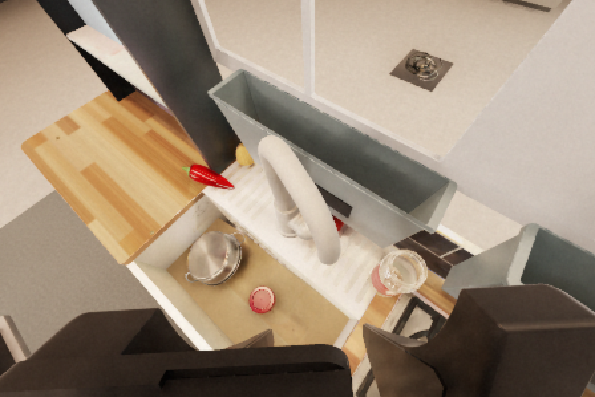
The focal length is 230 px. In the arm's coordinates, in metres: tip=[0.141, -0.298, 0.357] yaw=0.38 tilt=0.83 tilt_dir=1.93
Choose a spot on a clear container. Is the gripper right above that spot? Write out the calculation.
Clear container: pixel (404, 267)
Where the gripper would land: (315, 321)
Offset right in the picture ≈ 0.118 m
Offset up in the picture ≈ 0.058 m
Picture right, in the arm's axes = (cos(yaw), sin(yaw)) = (cos(0.38), sin(0.38)) = (0.929, 0.371)
Picture up, in the arm's axes = (-sin(yaw), cos(yaw)) = (-0.371, 0.929)
Move = offset right × picture right + offset up × picture up = 0.118 × (0.929, 0.371) + 0.058 × (-0.371, 0.929) = (0.088, 0.098) m
Target = tip + move = (0.141, -0.298) + (0.088, 0.098) = (0.229, -0.200) m
Length of the move = √(0.088² + 0.098²) = 0.132 m
Lined up (within 0.02 m)? 0.132 ≥ 0.02, so no
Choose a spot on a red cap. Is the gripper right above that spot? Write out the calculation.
Red cap: pixel (266, 300)
Where the gripper would land: (315, 321)
Offset right in the picture ≈ -0.081 m
Offset up in the picture ≈ 0.037 m
Picture right, in the arm's axes = (cos(yaw), sin(yaw)) = (cos(0.38), sin(0.38)) = (0.929, 0.371)
Picture up, in the arm's axes = (-sin(yaw), cos(yaw)) = (-0.371, 0.929)
Move = offset right × picture right + offset up × picture up = -0.081 × (0.929, 0.371) + 0.037 × (-0.371, 0.929) = (-0.089, 0.004) m
Target = tip + move = (0.141, -0.298) + (-0.089, 0.004) = (0.052, -0.294) m
Length of the move = √((-0.089)² + 0.004²) = 0.089 m
Lined up (within 0.02 m)? 0.089 ≥ 0.02, so no
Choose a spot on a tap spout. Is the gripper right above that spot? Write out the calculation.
Tap spout: pixel (274, 156)
Where the gripper would land: (315, 321)
Offset right in the picture ≈ -0.021 m
Offset up in the picture ≈ 0.107 m
Picture right, in the arm's axes = (cos(yaw), sin(yaw)) = (cos(0.38), sin(0.38)) = (0.929, 0.371)
Picture up, in the arm's axes = (-sin(yaw), cos(yaw)) = (-0.371, 0.929)
Move = offset right × picture right + offset up × picture up = -0.021 × (0.929, 0.371) + 0.107 × (-0.371, 0.929) = (-0.059, 0.092) m
Target = tip + move = (0.141, -0.298) + (-0.059, 0.092) = (0.082, -0.206) m
Length of the move = √((-0.059)² + 0.092²) = 0.109 m
Lined up (within 0.02 m)? 0.109 ≥ 0.02, so no
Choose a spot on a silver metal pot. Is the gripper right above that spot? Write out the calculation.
Silver metal pot: pixel (223, 251)
Where the gripper would land: (315, 321)
Offset right in the picture ≈ -0.150 m
Offset up in the picture ≈ 0.117 m
Picture right, in the arm's axes = (cos(yaw), sin(yaw)) = (cos(0.38), sin(0.38)) = (0.929, 0.371)
Picture up, in the arm's axes = (-sin(yaw), cos(yaw)) = (-0.371, 0.929)
Move = offset right × picture right + offset up × picture up = -0.150 × (0.929, 0.371) + 0.117 × (-0.371, 0.929) = (-0.183, 0.053) m
Target = tip + move = (0.141, -0.298) + (-0.183, 0.053) = (-0.042, -0.245) m
Length of the move = √((-0.183)² + 0.053²) = 0.191 m
Lined up (within 0.02 m)? 0.191 ≥ 0.02, so no
